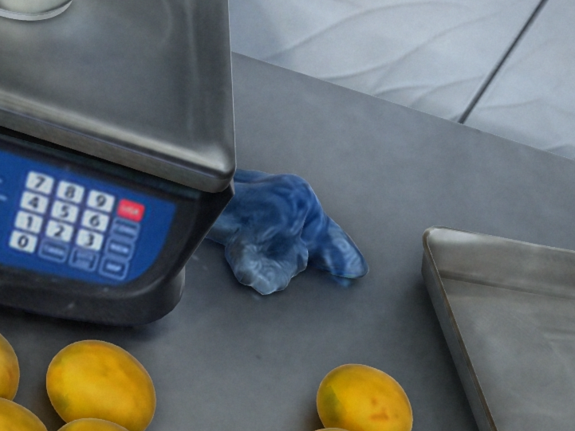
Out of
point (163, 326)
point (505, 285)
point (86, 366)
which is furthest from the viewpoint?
point (505, 285)

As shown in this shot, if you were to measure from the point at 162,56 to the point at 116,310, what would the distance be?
0.18m

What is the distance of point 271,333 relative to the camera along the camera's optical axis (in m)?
1.28

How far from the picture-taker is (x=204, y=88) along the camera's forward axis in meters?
1.24

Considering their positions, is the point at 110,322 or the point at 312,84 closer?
the point at 110,322

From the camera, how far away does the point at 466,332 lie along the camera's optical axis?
1380 millimetres

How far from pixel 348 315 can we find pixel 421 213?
6.41 inches

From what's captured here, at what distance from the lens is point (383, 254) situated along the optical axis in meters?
1.41

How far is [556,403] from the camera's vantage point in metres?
1.37

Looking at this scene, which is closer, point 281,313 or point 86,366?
point 86,366

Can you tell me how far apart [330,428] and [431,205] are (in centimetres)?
32.7

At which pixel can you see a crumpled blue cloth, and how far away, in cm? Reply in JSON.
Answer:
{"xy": [285, 211], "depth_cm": 131.8}

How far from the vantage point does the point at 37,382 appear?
1154 mm

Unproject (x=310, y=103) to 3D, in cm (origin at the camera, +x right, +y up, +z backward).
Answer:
(1.9, 9.1, -151.1)

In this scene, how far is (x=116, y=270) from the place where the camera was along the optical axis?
46.59 inches

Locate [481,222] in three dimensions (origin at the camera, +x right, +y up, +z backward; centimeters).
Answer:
(15.6, -0.6, -149.7)

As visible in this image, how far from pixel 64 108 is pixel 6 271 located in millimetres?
108

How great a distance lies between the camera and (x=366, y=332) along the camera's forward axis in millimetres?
1332
